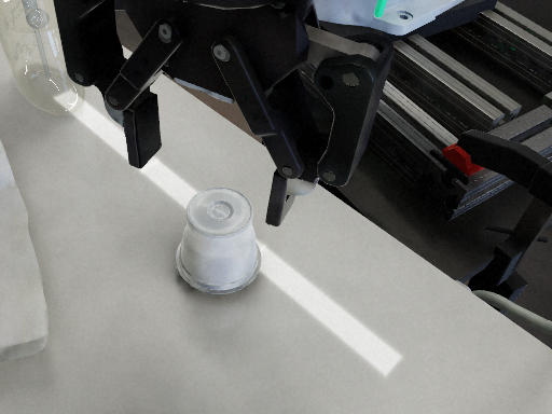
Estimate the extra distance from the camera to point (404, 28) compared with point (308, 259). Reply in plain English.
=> The camera's distance to point (404, 28) is greater than its distance to point (308, 259) by 16.3cm.
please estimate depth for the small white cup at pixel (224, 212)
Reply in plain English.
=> The small white cup at pixel (224, 212) appears at a camera distance of 31.0cm.
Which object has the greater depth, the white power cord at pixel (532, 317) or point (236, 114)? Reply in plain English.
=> Ranking the white power cord at pixel (532, 317) and point (236, 114) by depth, the farther comes out as point (236, 114).
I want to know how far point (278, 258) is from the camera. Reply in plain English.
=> Along the camera's viewing axis, point (278, 258) is 35.5cm out.
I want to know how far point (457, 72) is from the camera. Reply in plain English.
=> The depth of point (457, 72) is 51.0cm.
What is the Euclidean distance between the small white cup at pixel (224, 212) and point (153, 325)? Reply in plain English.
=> Between the small white cup at pixel (224, 212) and point (153, 325), the distance is 7.5cm.
